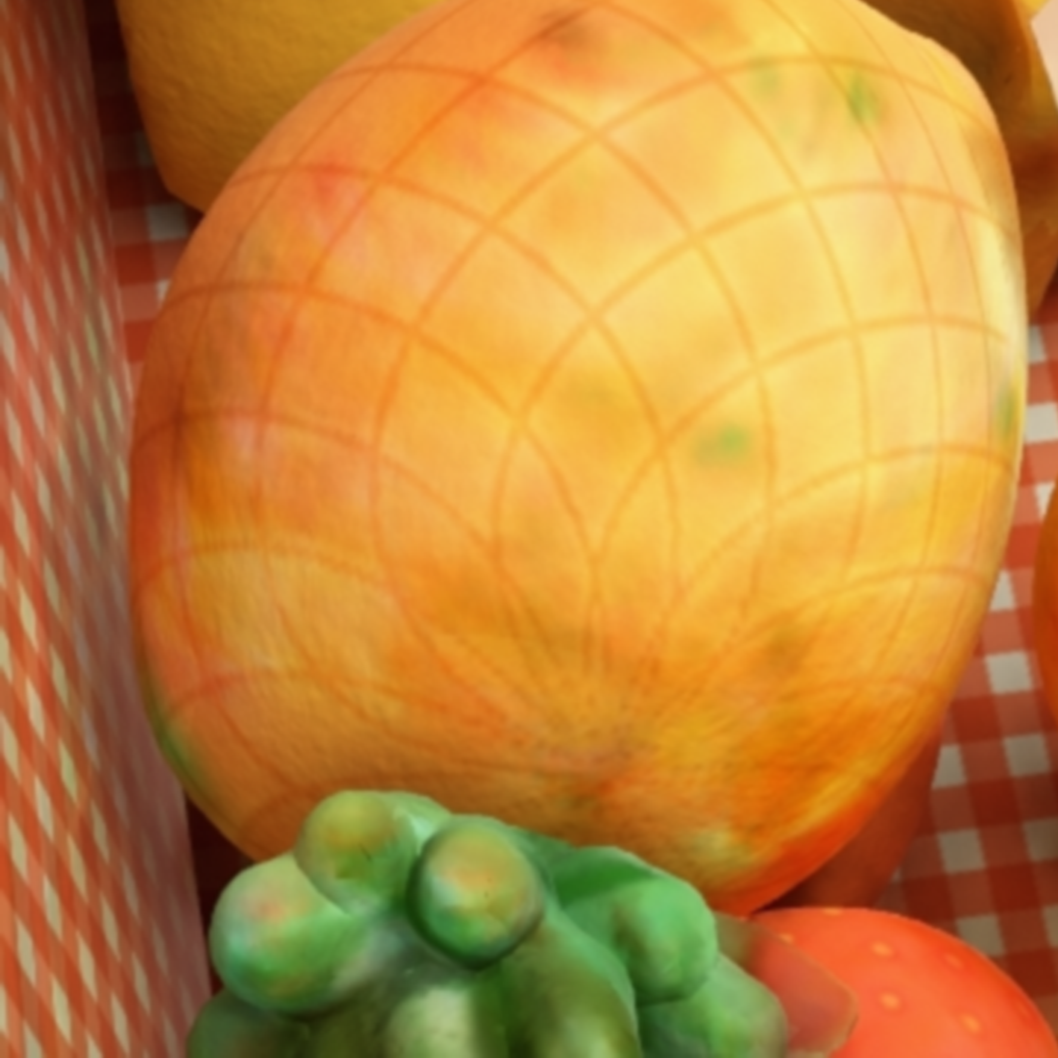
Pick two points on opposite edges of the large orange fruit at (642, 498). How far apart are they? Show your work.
Physical size ≈ 7.3 cm
Endpoints: (129, 498), (1016, 498)
Apparent size = 1016 − 129 = 887 px
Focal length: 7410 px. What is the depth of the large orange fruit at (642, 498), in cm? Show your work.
Distance from the camera = focal length × physical size / apparent size = 7410 × 7.3 / 887 = 61.0 cm
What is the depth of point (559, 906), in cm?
57.8
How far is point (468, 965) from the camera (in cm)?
56.7
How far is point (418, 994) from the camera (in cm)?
56.6
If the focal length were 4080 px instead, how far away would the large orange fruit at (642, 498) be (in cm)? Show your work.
Distance from the camera = focal length × physical size / apparent size = 4080 × 7.3 / 887 = 33.6 cm
